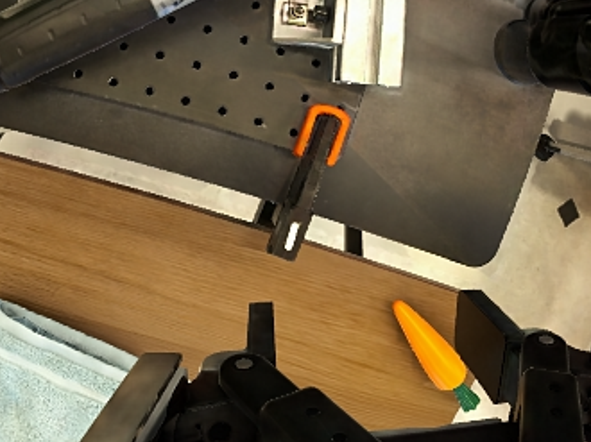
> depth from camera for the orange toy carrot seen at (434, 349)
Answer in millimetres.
About 409 millimetres
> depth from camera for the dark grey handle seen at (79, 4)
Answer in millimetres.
About 273 millimetres
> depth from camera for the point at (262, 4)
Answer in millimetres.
About 337 millimetres
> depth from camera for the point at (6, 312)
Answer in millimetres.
About 361 millimetres
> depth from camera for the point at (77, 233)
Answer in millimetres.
About 369 millimetres
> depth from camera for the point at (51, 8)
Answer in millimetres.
About 273 millimetres
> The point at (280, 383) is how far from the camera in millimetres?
About 107 millimetres
